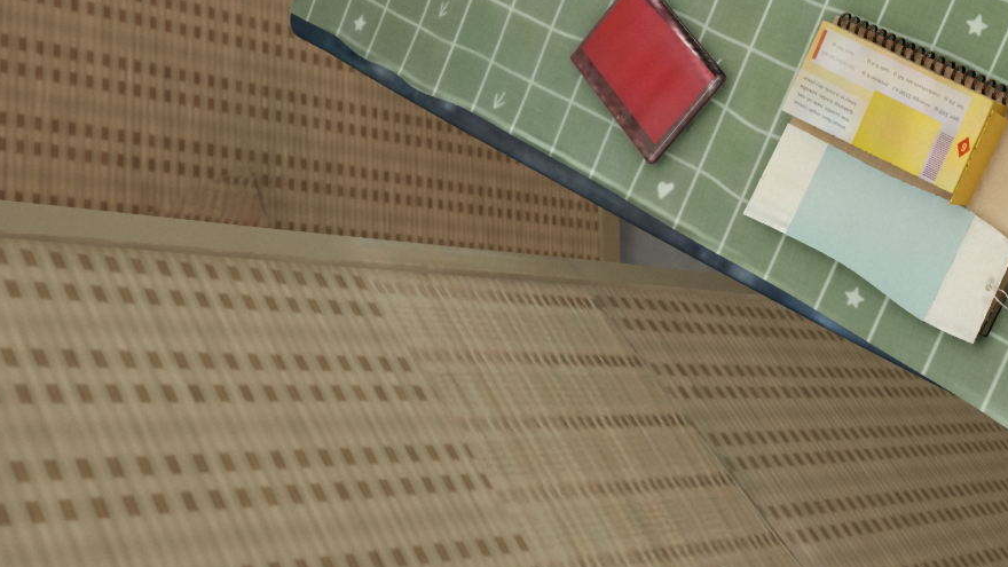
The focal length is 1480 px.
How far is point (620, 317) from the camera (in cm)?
122.0
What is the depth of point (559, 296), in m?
1.180
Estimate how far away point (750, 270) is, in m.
1.081
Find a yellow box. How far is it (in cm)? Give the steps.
Pixel: (889, 118)
Opposite edges: (875, 156), (919, 64)
Size in pixels = sqrt((919 - 875)^2 + (156 - 64)^2) = 102 px
Real size: about 6.7 cm
Distance from the camera = focal length * real size / size in pixels = 1480 * 6.7 / 102 = 97.2 cm
